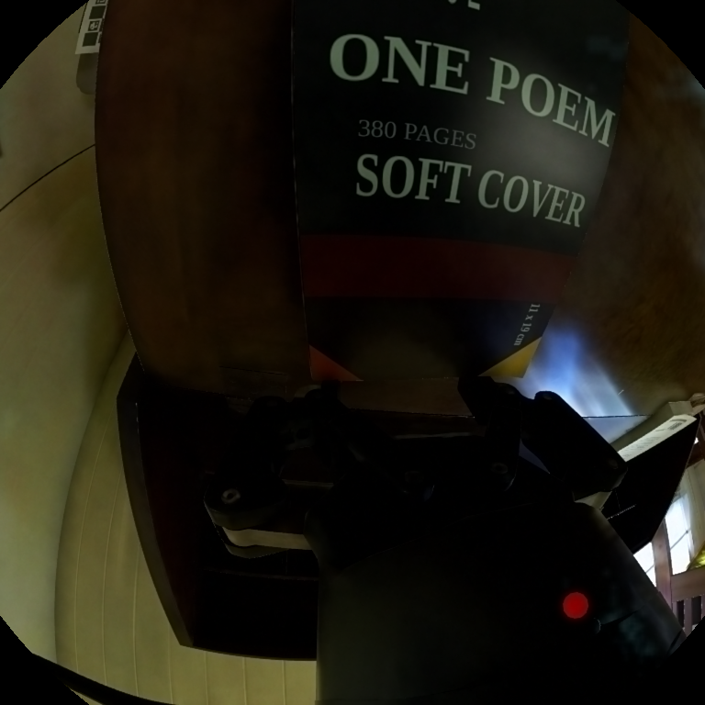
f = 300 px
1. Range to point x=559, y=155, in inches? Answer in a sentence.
The camera sees point x=559, y=155 at a depth of 2.7 in.
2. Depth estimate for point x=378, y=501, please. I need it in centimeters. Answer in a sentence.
From where the picture was taken, point x=378, y=501 is about 7.5 cm away.
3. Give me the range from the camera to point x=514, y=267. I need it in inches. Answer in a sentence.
In this image, the depth of point x=514, y=267 is roughly 3.9 in.
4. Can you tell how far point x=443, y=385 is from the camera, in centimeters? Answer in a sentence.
Along the camera's viewing axis, point x=443, y=385 is 19.5 cm out.
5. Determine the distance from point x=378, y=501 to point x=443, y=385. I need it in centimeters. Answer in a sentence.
Taking depth into account, point x=378, y=501 and point x=443, y=385 are 13.2 cm apart.
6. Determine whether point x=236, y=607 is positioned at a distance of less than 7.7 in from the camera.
no
